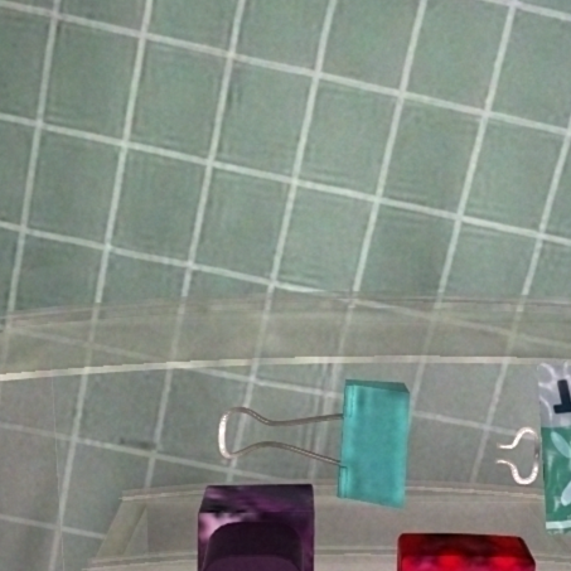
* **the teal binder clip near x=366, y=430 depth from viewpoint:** 20.7cm
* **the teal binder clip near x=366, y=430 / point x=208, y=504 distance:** 4.9cm
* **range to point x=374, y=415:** 20.5cm
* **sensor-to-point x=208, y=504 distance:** 20.2cm
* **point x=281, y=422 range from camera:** 20.9cm
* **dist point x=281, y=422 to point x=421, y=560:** 5.5cm
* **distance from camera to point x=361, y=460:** 20.8cm
